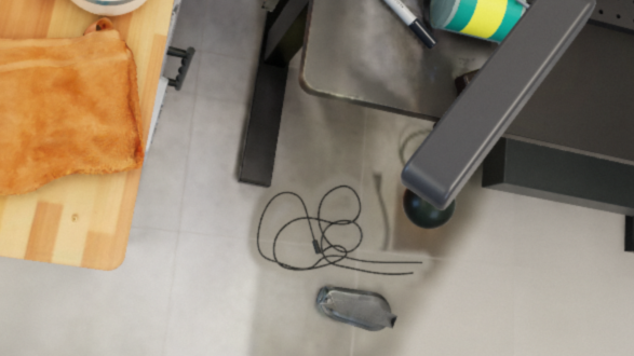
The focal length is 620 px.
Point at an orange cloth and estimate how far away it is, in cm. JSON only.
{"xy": [44, 136], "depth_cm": 69.3}
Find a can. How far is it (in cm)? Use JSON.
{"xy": [479, 8], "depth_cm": 65.5}
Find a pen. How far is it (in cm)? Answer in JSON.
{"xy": [425, 32], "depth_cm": 68.8}
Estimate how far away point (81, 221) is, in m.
0.707
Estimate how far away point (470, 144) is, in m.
0.377
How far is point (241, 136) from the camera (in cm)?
137.0
